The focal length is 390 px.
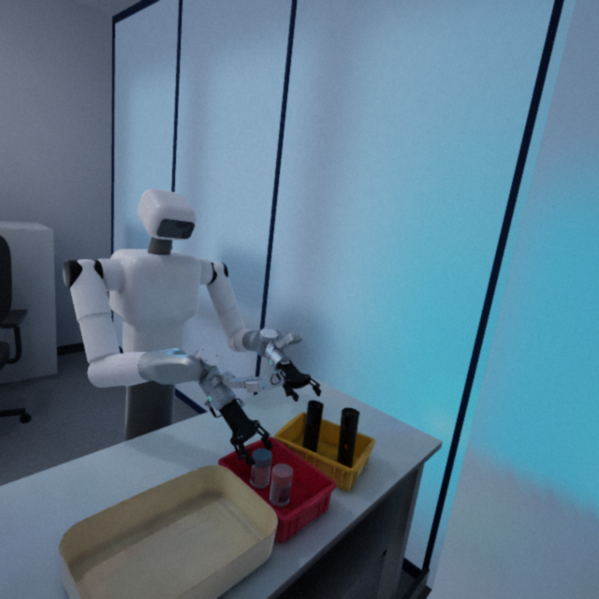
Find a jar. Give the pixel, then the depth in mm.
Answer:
[262,479], 959 mm

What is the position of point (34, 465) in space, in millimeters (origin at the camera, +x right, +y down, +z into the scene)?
(-1361, 852, 1979)

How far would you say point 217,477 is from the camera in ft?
3.02

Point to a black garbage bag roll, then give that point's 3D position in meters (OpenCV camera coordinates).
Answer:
[316, 412], at (0.048, 0.312, 1.068)

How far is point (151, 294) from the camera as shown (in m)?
1.22

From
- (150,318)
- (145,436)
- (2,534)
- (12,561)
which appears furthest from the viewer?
(150,318)

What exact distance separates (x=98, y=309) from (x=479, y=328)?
1220 mm

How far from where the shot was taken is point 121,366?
39.51 inches

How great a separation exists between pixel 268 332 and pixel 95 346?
0.50 metres

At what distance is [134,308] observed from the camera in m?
1.20

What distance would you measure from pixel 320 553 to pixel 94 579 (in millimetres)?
433

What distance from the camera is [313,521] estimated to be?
2.912ft

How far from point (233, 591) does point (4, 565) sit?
1.381ft

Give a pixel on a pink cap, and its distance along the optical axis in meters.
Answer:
(283, 473), 0.908 meters

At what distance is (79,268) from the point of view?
43.44 inches

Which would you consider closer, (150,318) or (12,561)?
(12,561)

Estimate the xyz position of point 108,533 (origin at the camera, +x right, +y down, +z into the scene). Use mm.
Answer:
(-378, 463, 761)

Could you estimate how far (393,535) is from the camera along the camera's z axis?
1.34 m

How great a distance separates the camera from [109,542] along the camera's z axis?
0.76 metres

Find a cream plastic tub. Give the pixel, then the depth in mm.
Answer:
(144, 542), 779 mm

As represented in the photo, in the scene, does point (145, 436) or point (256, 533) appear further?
point (145, 436)
